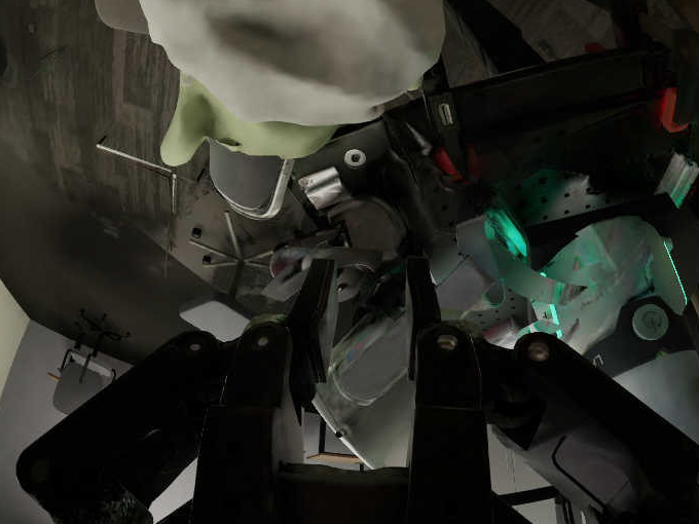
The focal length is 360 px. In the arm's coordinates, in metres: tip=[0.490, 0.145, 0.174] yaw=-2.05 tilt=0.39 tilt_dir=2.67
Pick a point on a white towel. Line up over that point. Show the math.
White towel: pixel (221, 8)
Spot straight below the gripper: (377, 112)
Offset right in the image: about -0.067 m
Offset up in the image: about 0.077 m
Image right, in the arm's axes = (cos(yaw), sin(yaw)) = (cos(-2.05), sin(-2.05)) = (-0.461, -0.887)
Image up, in the arm's axes = (-sin(yaw), cos(yaw)) = (0.887, -0.461)
Move = offset right * image right + offset up * image up = -0.067 * (-0.461, -0.887) + 0.077 * (0.887, -0.461) = (0.099, 0.024) m
Goal = tip + move = (0.490, 0.145) + (0.099, 0.024) = (0.589, 0.169) m
Length of the move = sqrt(0.099^2 + 0.024^2) = 0.102 m
Lined up to begin with (within 0.02 m)? 0.102 >= 0.02, so no
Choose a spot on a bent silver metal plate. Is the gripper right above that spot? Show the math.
Bent silver metal plate: pixel (330, 191)
Spot straight below the gripper: (377, 112)
Offset right in the image: about -0.052 m
Offset up in the image: about -0.126 m
Image right, in the arm's axes = (cos(yaw), sin(yaw)) = (cos(-2.05), sin(-2.05)) = (-0.461, -0.887)
Image up, in the arm's axes = (-sin(yaw), cos(yaw)) = (0.887, -0.461)
Move = offset right * image right + offset up * image up = -0.052 * (-0.461, -0.887) + (-0.126) * (0.887, -0.461) = (-0.088, 0.104) m
Goal = tip + move = (0.490, 0.145) + (-0.088, 0.104) = (0.402, 0.249) m
Length of the move = sqrt((-0.088)^2 + 0.104^2) = 0.136 m
Lined up (within 0.02 m)? 0.136 >= 0.02, so no
